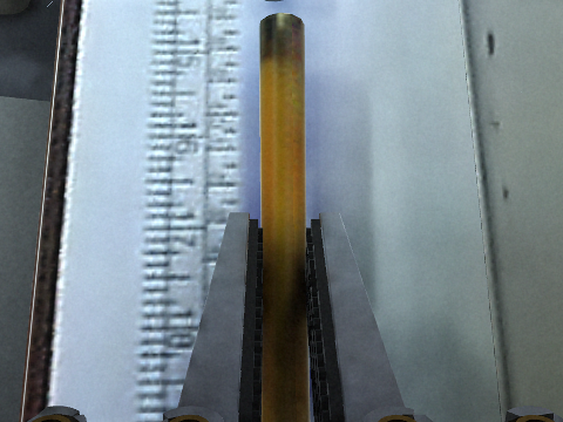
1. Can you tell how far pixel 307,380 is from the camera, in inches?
~7.5 in
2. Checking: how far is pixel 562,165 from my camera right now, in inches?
~8.9 in
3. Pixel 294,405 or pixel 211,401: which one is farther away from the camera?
pixel 294,405
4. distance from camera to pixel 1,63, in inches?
~43.4 in
